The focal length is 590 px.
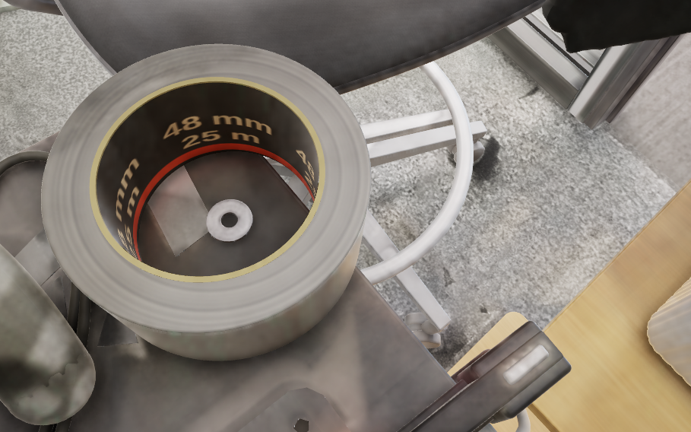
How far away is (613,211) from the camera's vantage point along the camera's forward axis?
3.885ft

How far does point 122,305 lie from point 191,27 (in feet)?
0.90

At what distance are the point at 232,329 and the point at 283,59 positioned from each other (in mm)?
103

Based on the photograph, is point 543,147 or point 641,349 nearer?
point 641,349

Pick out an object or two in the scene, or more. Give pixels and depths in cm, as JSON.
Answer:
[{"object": "clamp", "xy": [482, 383], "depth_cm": 18.2}, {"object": "washer", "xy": [222, 210], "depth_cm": 24.9}]

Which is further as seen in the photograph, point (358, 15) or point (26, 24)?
point (26, 24)

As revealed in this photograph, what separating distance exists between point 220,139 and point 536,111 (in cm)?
114.5

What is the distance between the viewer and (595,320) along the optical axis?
0.40 m

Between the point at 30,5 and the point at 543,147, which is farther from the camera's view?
the point at 543,147

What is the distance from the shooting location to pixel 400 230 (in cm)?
115.8

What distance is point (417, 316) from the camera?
102.7 cm

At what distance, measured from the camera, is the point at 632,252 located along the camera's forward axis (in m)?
0.42

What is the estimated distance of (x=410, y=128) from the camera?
96.0 centimetres

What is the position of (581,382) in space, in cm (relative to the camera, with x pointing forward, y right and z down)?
(38.0, 15.2, 10.7)

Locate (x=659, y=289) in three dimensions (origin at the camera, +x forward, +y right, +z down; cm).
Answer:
(40.6, 21.7, 5.1)

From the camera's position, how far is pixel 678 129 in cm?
126.6

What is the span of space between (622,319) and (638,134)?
999 mm

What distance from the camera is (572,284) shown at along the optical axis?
111.9cm
